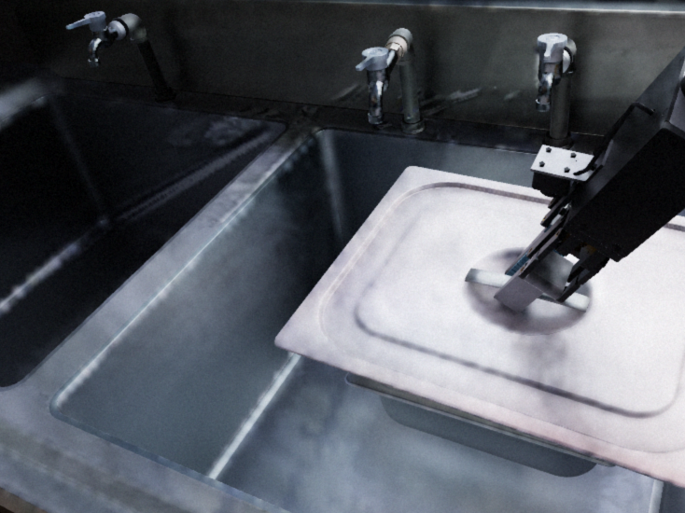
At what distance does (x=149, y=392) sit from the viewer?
0.71 metres

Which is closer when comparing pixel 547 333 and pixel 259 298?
pixel 547 333

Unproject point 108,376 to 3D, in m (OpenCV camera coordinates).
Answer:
(-0.231, 0.118, 0.653)

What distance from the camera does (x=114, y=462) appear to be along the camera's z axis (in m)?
0.54

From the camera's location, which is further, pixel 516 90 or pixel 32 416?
pixel 516 90

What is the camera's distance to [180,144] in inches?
42.89

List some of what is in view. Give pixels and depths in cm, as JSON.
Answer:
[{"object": "tap lever", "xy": [548, 48], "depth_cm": 63.3}]

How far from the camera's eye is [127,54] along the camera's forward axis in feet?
3.63

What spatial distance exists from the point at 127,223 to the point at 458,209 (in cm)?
88.4

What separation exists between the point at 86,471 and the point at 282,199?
441 mm

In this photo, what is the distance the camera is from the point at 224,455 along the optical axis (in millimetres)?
859

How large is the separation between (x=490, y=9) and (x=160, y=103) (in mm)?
554

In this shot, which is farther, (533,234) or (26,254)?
(26,254)

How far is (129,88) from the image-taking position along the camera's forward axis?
113.8 centimetres

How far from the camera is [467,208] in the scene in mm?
609

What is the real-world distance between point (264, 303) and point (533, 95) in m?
0.43

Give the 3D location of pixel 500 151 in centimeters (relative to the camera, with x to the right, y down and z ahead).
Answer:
(19.6, -13.0, 81.6)

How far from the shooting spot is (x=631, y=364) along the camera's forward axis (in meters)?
0.46
